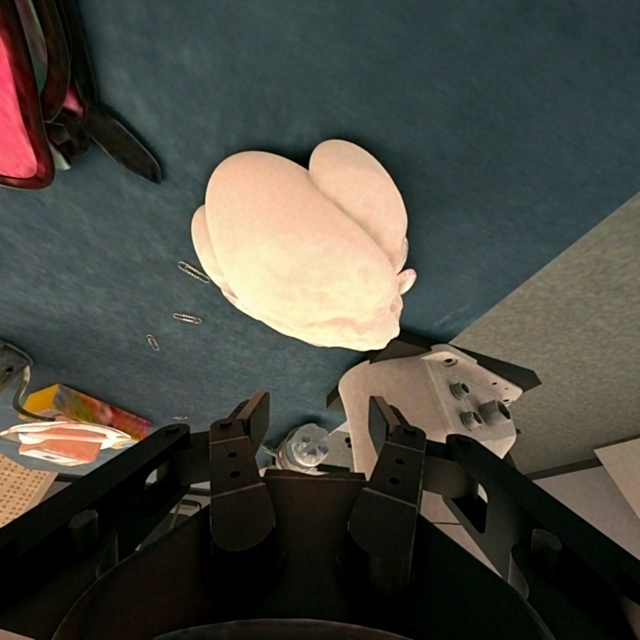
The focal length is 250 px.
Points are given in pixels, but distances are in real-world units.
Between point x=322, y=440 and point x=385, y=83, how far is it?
43.1cm
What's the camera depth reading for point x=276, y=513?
6.1cm
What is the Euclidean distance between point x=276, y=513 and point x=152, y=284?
23.4cm
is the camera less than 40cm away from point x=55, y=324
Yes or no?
Yes
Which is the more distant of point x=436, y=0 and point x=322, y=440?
Point x=322, y=440
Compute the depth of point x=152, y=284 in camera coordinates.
22.8cm
